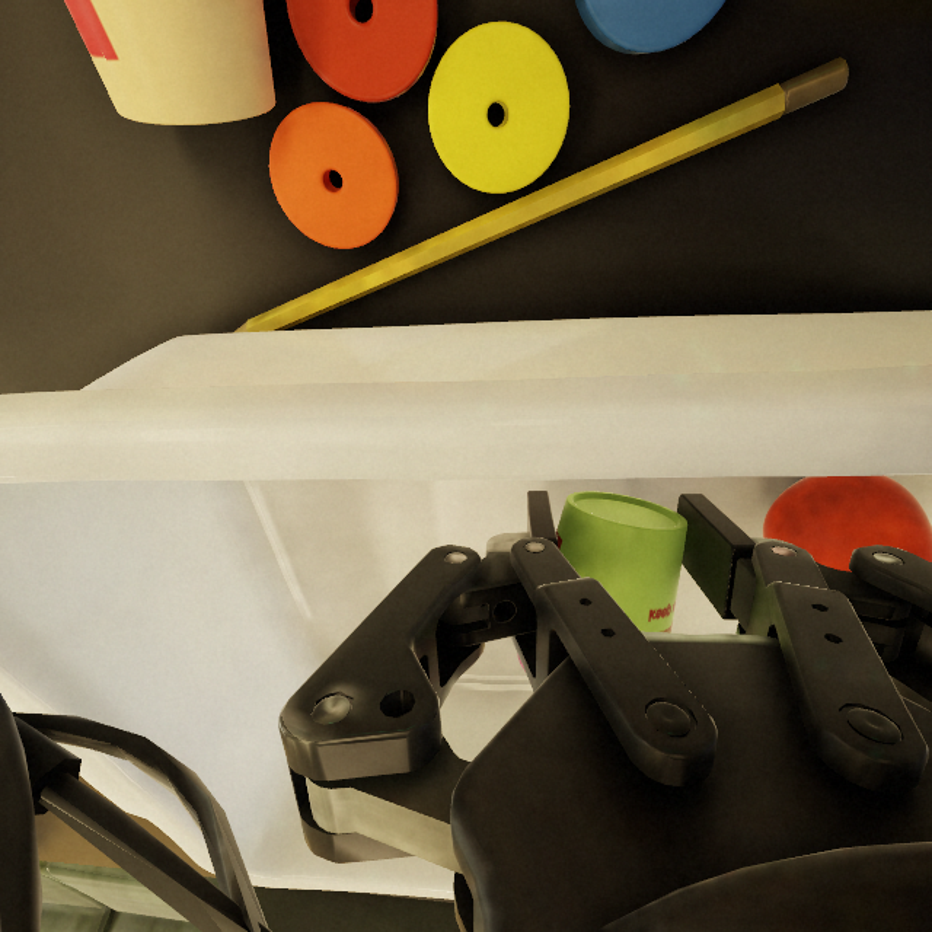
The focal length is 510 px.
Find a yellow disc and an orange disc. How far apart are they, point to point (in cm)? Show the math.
Yellow disc: at (510, 50), depth: about 12.0 cm
Orange disc: at (367, 194), depth: about 14.1 cm
Gap across the image: about 4.4 cm
Depth gap = 14.1 - 12.0 = 2.1 cm
Total distance = sqrt(gap across the image^2 + depth gap^2) = sqrt(4.4^2 + 2.1^2) = 4.9 cm
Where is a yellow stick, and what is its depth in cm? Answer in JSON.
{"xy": [514, 220], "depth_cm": 14.5}
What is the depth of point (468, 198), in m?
0.149
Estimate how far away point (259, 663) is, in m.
0.247
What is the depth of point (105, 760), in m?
0.166
